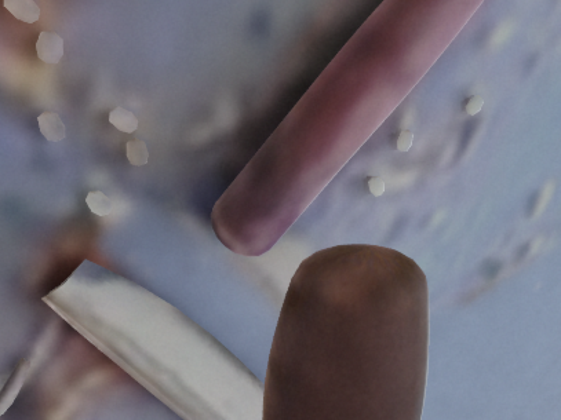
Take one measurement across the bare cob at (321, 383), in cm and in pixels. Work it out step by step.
Real size ≈ 2.7 cm
Endpoints: (264, 379), (425, 391)
Size in the image = √((425 − 264)² + (391 − 379)²) = 161 px
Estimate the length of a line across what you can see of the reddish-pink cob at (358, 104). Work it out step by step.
Real size ≈ 2.8 cm
Endpoints: (321, 72), (381, 123)
Size in the image = √((381 − 321)² + (123 − 72)²) = 79 px
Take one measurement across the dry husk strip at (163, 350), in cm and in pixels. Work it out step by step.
Real size ≈ 3.4 cm
Endpoints: (137, 382), (190, 319)
Size in the image = √((190 − 137)² + (382 − 319)²) = 82 px
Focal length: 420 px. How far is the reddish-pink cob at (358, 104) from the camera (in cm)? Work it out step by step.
Distance from the camera = focal length × real size / size in the image = 420 × 2.8 / 79 = 14.9 cm
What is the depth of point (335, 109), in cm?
14.2
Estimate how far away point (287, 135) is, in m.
0.14
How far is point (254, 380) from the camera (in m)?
0.19
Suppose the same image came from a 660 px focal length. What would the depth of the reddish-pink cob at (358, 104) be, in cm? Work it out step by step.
Distance from the camera = focal length × real size / size in the image = 660 × 2.8 / 79 = 23.4 cm
